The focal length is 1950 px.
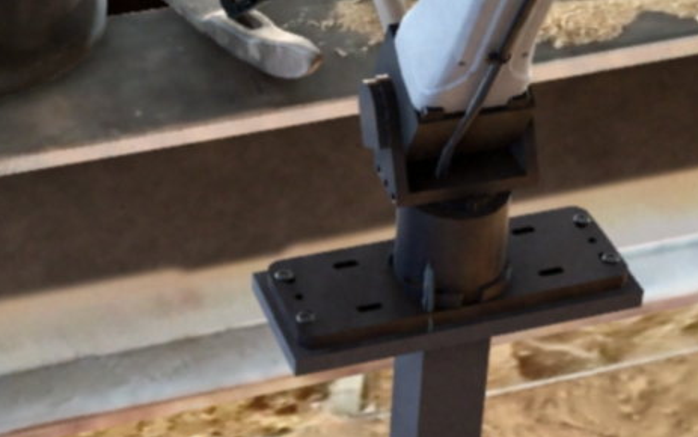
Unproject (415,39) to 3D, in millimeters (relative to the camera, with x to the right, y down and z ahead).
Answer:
(34, -93, 1014)

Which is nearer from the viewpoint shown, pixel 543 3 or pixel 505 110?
pixel 543 3

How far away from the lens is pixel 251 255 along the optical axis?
4.677 ft

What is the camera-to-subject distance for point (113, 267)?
54.66 inches

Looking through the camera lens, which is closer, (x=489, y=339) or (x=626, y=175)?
(x=489, y=339)

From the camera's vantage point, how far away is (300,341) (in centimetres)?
107.4

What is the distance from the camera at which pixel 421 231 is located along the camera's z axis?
1.074 m

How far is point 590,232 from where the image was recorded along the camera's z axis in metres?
1.152

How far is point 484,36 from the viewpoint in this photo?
3.163ft

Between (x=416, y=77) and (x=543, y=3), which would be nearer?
(x=543, y=3)

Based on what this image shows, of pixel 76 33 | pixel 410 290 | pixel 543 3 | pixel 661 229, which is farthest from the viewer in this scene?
pixel 661 229

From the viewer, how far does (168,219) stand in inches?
54.32

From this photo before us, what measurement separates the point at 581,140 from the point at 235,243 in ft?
0.894

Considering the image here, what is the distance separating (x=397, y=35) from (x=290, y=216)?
399 mm

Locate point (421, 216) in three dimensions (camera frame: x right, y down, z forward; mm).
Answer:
(39, -1, 1068)

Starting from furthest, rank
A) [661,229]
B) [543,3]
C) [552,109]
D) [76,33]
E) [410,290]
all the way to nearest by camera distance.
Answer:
[661,229], [552,109], [76,33], [410,290], [543,3]

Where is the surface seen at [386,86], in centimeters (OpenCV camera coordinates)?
(2.0, -7.1, 105.0)

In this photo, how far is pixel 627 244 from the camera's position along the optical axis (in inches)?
61.07

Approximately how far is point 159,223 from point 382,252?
0.962 ft

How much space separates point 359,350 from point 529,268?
0.379ft

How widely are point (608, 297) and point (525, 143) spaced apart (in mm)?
112

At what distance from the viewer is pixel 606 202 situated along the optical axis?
1516 millimetres

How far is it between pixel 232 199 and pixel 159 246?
0.206ft
